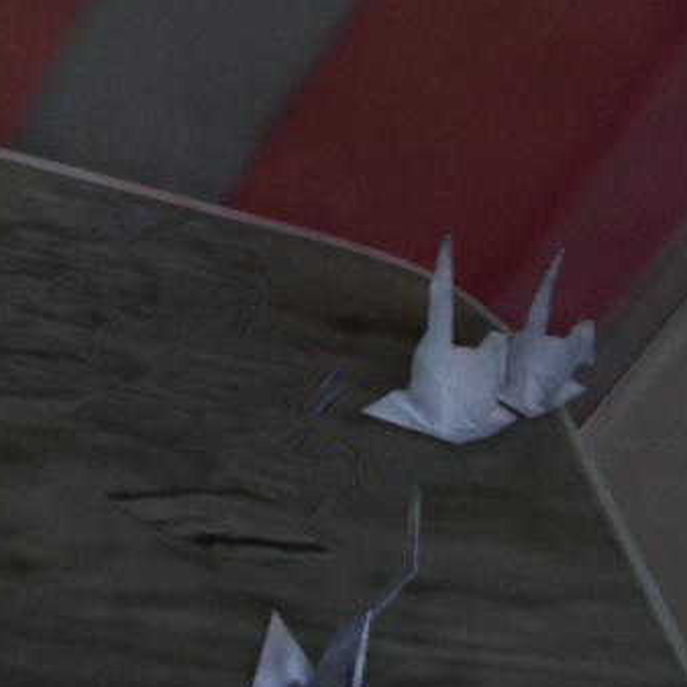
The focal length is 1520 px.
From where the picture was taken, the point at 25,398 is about 37 cm away.
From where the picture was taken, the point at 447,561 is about 40 cm away.
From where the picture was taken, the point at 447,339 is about 44 cm away.
